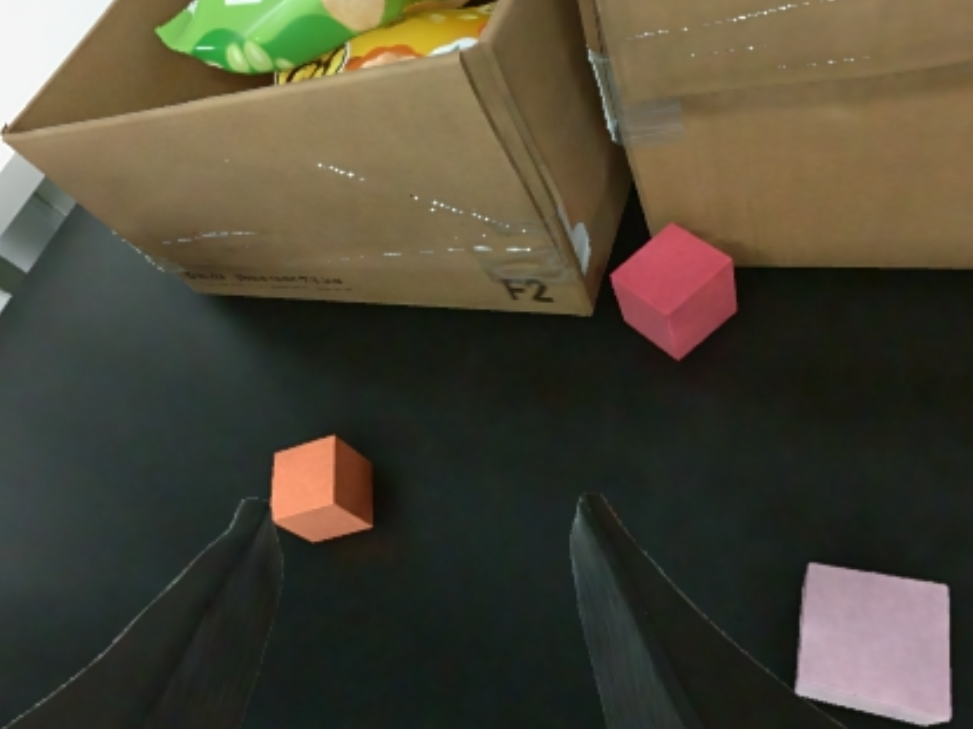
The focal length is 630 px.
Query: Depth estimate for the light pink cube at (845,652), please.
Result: Its depth is about 7.1 inches.
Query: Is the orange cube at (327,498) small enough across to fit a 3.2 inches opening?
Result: Yes
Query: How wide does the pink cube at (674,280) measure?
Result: Somewhere near 2.0 inches.
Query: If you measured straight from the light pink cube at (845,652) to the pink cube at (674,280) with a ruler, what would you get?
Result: I'd say 5.7 inches.
